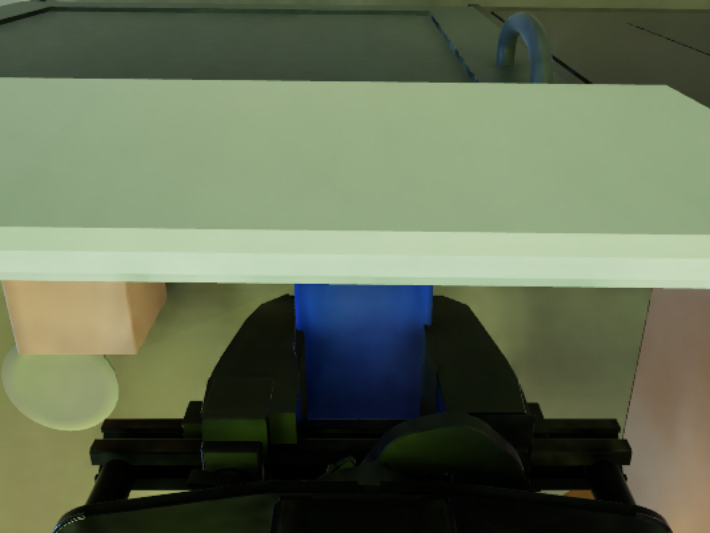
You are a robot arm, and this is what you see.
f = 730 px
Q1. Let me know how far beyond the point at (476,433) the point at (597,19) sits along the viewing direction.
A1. 38cm

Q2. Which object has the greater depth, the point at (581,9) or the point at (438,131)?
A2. the point at (581,9)

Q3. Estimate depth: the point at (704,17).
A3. 52cm

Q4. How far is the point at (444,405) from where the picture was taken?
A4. 13cm

